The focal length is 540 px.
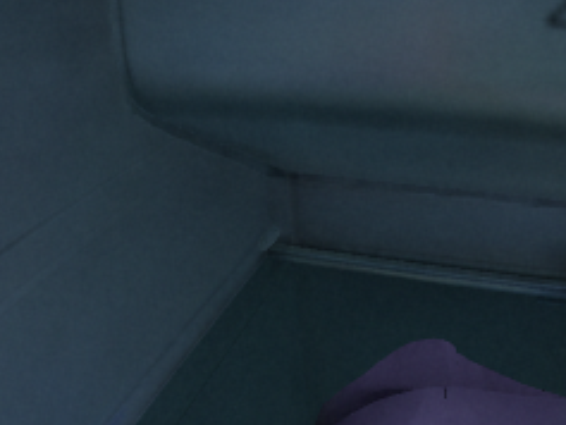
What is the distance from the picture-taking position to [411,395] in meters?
0.09

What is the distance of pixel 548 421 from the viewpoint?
3.44 inches

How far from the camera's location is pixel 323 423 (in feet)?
0.40

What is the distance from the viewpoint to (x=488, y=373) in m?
0.11

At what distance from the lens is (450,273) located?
0.916 ft
